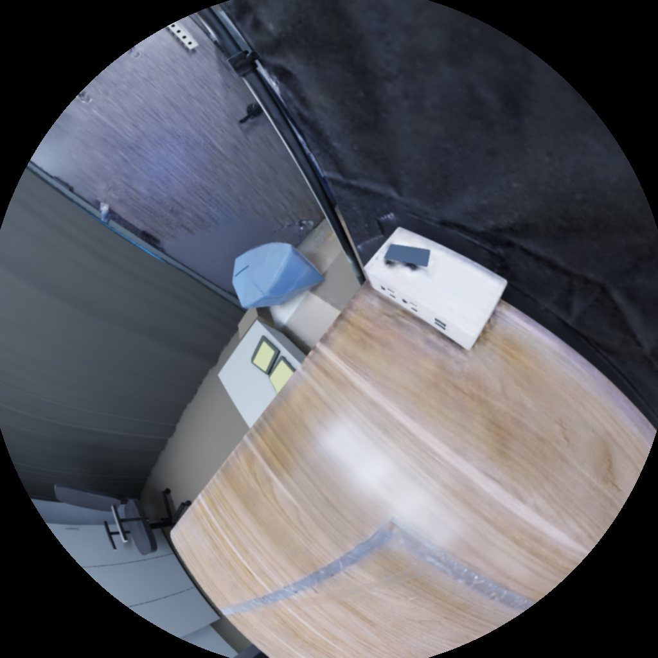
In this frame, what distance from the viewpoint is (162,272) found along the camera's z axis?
103.2cm

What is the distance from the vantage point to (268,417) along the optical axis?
0.957 feet

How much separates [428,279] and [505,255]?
0.101 meters

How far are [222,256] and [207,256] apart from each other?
98 mm

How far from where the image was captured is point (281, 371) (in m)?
1.030

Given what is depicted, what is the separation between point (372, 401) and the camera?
0.245 metres

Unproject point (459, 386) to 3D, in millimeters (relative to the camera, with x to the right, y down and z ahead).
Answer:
(133, 59, 211)

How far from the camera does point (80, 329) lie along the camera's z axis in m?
0.775

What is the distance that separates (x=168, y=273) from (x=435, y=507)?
1.407 metres

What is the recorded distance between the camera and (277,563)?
8.20 inches

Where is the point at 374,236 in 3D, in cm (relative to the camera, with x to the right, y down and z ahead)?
(8.4, -17.0, 40.9)

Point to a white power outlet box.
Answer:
(470, 301)

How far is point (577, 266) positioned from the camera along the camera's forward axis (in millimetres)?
120

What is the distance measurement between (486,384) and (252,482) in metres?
0.315

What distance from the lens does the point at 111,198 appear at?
0.652m

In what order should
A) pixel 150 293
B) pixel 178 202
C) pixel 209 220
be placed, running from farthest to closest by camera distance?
pixel 209 220
pixel 150 293
pixel 178 202

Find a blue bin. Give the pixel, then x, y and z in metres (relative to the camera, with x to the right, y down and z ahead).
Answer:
[271, 282], at (-0.267, -0.217, 1.065)

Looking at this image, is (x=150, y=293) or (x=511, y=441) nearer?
(x=511, y=441)

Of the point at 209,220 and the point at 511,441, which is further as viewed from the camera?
the point at 209,220
